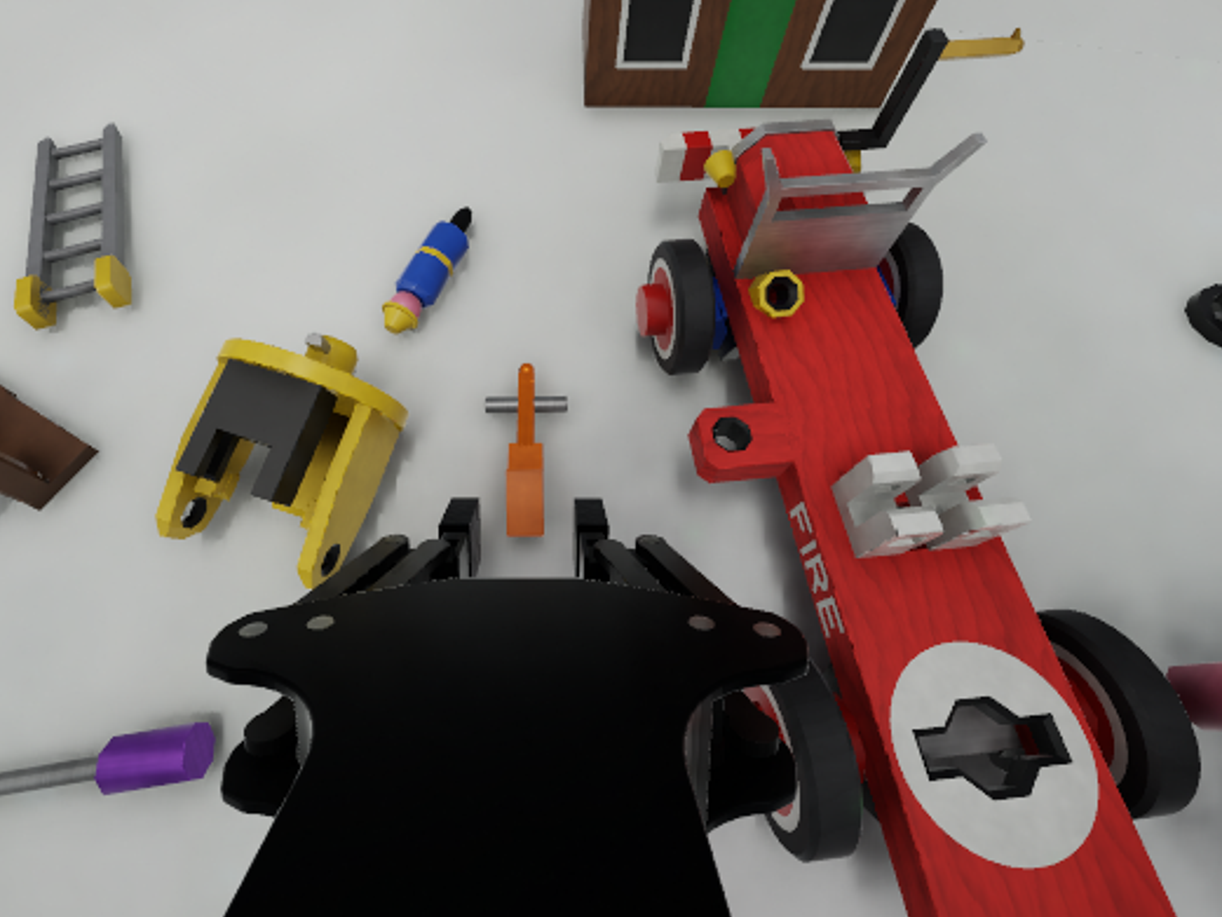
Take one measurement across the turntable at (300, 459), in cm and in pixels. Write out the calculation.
Actual size ≈ 5.9 cm
Opposite edges: (192, 413), (377, 492)
Apparent size = √((377 − 192)² + (492 − 413)²) = 201 px
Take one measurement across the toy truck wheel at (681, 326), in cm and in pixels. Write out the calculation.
Actual size ≈ 4.6 cm
Opposite edges: (681, 239), (681, 375)
Apparent size = 375 − 239 = 136 px
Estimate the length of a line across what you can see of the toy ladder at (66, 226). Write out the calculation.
Actual size ≈ 3.8 cm
Opposite edges: (30, 229), (124, 223)
Apparent size = √((124 − 30)² + (229 − 223)²) = 94 px
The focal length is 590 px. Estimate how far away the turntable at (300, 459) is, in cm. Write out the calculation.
Depth = focal length × actual size ÷ apparent size = 590 × 5.9 ÷ 201 = 17.3 cm
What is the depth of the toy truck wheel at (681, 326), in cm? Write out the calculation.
Depth = focal length × actual size ÷ apparent size = 590 × 4.6 ÷ 136 = 20.0 cm
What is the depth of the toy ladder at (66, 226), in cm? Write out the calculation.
Depth = focal length × actual size ÷ apparent size = 590 × 3.8 ÷ 94 = 23.9 cm
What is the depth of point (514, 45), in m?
0.331
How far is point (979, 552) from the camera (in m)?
0.154
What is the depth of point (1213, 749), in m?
0.171
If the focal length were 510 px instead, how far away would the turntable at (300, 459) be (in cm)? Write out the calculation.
Depth = focal length × actual size ÷ apparent size = 510 × 5.9 ÷ 201 = 15.0 cm
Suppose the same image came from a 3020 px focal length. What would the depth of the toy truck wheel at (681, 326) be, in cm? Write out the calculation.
Depth = focal length × actual size ÷ apparent size = 3020 × 4.6 ÷ 136 = 102.1 cm
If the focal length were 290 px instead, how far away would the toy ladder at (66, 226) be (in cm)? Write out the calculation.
Depth = focal length × actual size ÷ apparent size = 290 × 3.8 ÷ 94 = 11.7 cm
